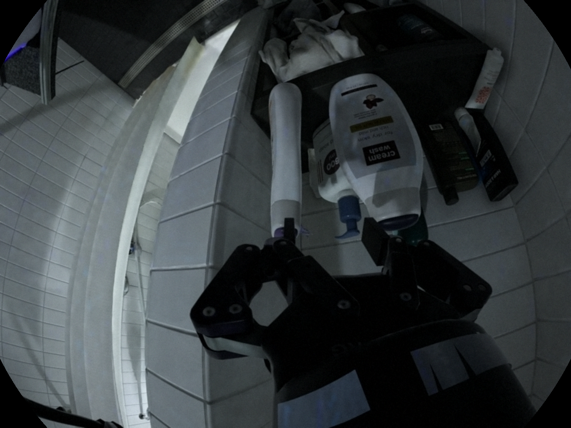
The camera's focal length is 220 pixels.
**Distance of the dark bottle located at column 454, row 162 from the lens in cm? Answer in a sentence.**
I'd estimate 28.7 cm.

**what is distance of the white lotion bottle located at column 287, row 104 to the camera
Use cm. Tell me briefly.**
24.5 cm.

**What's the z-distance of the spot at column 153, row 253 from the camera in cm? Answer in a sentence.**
It's about 28.2 cm away.

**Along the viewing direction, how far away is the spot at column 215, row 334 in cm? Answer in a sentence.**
It's about 7.1 cm away.

